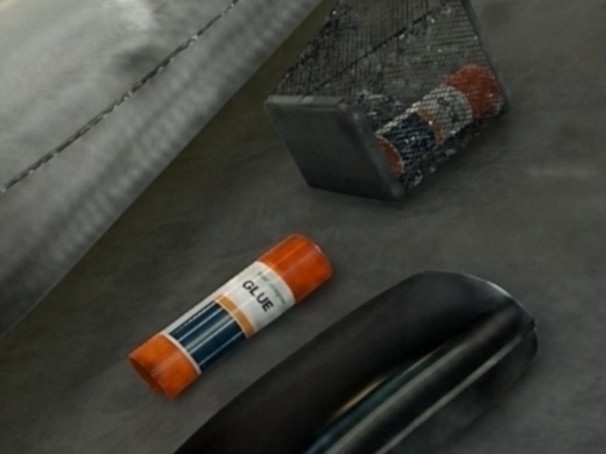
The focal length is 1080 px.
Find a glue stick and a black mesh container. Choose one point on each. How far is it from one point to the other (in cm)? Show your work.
Glue stick: pixel (245, 300), depth ≈ 53.0 cm
Black mesh container: pixel (335, 127), depth ≈ 59.3 cm
Offset across the image ≈ 10.0 cm
Depth offset = 59.3 - 53.0 = 6.3 cm
Total distance = √(offset across the image² + depth offset²) = √(10.0² + 6.3²) = 11.8 cm
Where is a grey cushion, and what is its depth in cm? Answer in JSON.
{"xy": [48, 110], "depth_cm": 59.8}
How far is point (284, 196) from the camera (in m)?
0.648
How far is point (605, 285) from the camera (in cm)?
47.0
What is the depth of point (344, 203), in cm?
61.8
